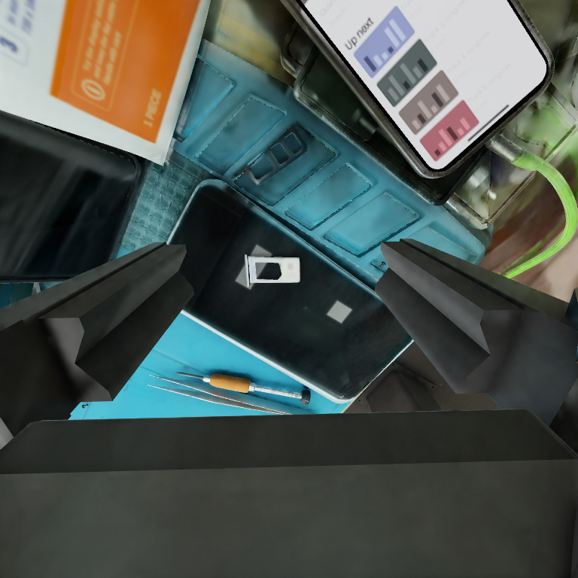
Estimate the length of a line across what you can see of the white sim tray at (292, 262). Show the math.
True span ≈ 3.1 cm
Opposite edges: (245, 270), (299, 268)
Span in pixels = sqrt((299 - 245)^2 + (270 - 268)^2) = 54 px
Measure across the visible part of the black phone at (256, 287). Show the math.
True span ≈ 16.1 cm
Opposite edges: (174, 227), (377, 375)
Span in pixels = sqrt((377 - 174)^2 + (375 - 227)^2) = 251 px
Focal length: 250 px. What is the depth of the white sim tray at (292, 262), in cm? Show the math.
Distance from the camera = focal length * true span / span in pixels = 250 * 3.1 / 54 = 14.4 cm
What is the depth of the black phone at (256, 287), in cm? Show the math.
Distance from the camera = focal length * true span / span in pixels = 250 * 16.1 / 251 = 16.0 cm
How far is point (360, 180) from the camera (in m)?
0.143
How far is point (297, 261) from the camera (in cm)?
14.6
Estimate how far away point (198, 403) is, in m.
0.199
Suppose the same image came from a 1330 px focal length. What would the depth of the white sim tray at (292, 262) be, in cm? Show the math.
Distance from the camera = focal length * true span / span in pixels = 1330 * 3.1 / 54 = 76.4 cm
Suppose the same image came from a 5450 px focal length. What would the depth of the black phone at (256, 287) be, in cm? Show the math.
Distance from the camera = focal length * true span / span in pixels = 5450 * 16.1 / 251 = 349.6 cm
